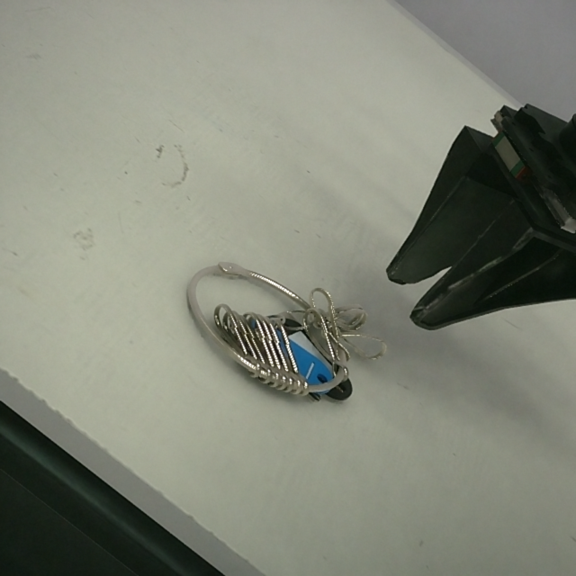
Say whether the silver keyring at pixel column 268, row 359 is located less than 510 mm from the camera that shot this. Write 1 for yes and 0 for no.

0

How far away does pixel column 218, row 546 sit from the point where this was shot in mm? Reply in plain English.

Somewhere near 571 mm.

Estimate how far from the lens pixel column 440, row 528 is. [mm] Reply in plain English.

Its depth is about 673 mm.

Is it more than 330 mm from the camera to pixel column 286, row 265? Write 1 for yes and 0 for no.

1

Give me the direct distance from pixel column 218, row 546 to the silver keyring at pixel column 268, row 359. [mm] Reply in plain English.

Roughly 117 mm.

How far does pixel column 402, row 220 lie from the point of view of this shot in mm? Reply in plain English.

About 897 mm from the camera.

